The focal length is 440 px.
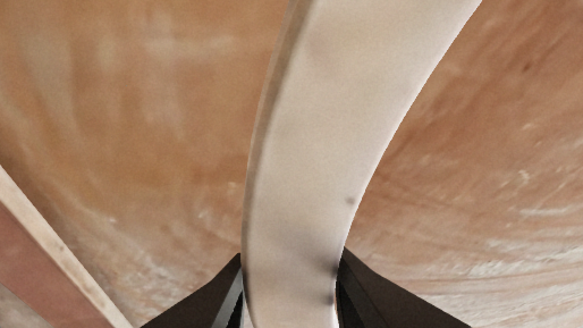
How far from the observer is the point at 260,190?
0.121 meters

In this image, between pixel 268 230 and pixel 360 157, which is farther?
pixel 268 230

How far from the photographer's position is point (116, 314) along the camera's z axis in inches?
14.87

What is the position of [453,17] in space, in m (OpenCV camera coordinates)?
(0.031, -0.028, 0.087)

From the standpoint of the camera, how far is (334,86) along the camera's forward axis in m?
0.098

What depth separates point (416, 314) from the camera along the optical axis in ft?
0.343

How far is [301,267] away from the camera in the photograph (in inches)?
5.82

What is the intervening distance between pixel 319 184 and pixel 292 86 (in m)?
0.032

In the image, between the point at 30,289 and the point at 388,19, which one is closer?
the point at 388,19

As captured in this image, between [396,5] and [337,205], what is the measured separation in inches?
2.32

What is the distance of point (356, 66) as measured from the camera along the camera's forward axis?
0.094 meters

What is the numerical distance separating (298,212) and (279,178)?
15mm

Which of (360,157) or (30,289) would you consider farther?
(30,289)

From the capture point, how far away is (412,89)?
9.8 centimetres

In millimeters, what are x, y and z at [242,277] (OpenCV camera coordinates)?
(-17, 40, 156)

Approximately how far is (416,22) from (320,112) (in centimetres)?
2.8

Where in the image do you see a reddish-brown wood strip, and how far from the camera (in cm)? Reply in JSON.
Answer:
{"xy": [57, 288], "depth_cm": 31.0}

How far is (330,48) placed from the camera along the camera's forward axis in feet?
0.299
